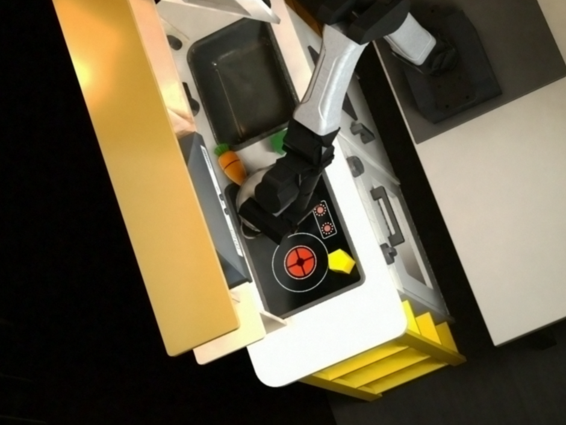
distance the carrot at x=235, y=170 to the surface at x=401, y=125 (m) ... 0.65
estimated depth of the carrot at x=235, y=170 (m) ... 2.74
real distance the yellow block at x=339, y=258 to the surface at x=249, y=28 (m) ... 0.51
